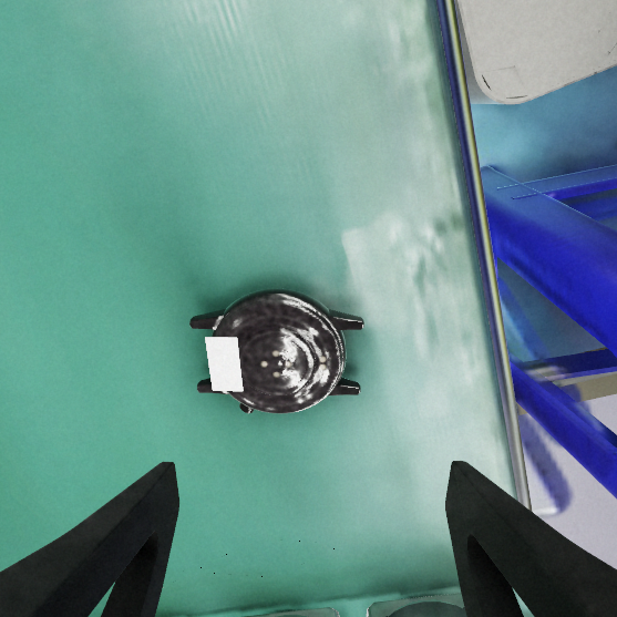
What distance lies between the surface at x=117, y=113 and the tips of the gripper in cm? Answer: 11.2cm.
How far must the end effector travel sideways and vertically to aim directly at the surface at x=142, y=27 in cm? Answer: 4.7cm to the left; 10.0cm up.
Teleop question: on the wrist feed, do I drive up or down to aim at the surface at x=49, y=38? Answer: Up.
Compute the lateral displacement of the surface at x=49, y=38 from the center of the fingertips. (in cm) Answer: 7.3cm to the left.
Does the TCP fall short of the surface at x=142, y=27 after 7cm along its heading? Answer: No.
